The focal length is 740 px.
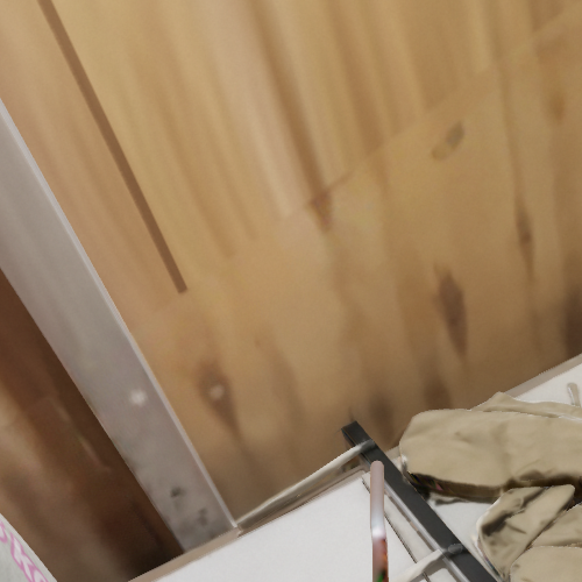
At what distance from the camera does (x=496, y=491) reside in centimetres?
62.9

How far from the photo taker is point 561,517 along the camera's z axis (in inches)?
21.55

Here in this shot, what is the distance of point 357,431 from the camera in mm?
752

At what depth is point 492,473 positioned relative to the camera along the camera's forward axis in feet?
2.069

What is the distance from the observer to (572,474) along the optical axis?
58.3 cm

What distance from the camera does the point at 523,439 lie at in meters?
0.631

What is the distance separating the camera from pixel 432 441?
0.697 metres

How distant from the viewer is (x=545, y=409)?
0.685 meters
